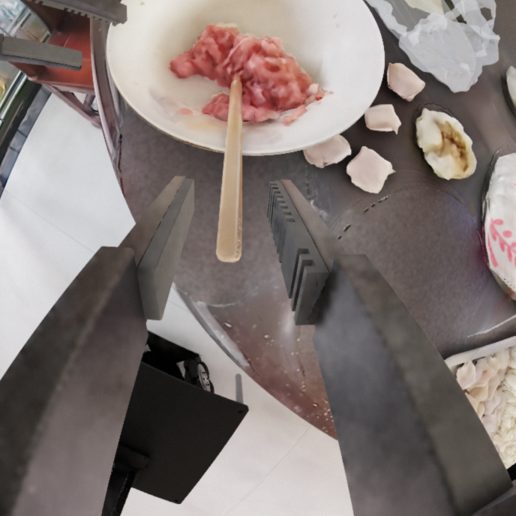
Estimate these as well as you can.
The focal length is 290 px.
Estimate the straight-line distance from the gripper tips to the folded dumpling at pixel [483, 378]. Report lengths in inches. 12.5 in.
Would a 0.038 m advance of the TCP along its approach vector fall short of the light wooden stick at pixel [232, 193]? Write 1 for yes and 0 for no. 0
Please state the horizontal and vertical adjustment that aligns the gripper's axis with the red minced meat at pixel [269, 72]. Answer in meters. It's 0.024 m to the right and 0.051 m up in the gripper's frame.
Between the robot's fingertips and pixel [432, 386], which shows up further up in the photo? The robot's fingertips are further up in the photo.
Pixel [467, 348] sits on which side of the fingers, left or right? Right!
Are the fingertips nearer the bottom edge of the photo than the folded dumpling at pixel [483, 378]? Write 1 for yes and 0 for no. 0.
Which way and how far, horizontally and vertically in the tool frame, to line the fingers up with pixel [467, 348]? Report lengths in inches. Aligning the claw with pixel [467, 348] in gripper coordinates takes 9.3 in to the right and 6.4 in down.
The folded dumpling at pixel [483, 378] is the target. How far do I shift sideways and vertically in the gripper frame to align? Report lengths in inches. To line the gripper up with the folded dumpling at pixel [483, 378] in its own frame, it should move 10.2 in to the right and 7.3 in down.
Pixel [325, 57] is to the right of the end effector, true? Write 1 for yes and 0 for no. 1
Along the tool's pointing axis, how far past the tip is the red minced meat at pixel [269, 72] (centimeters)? 10.0 cm more.
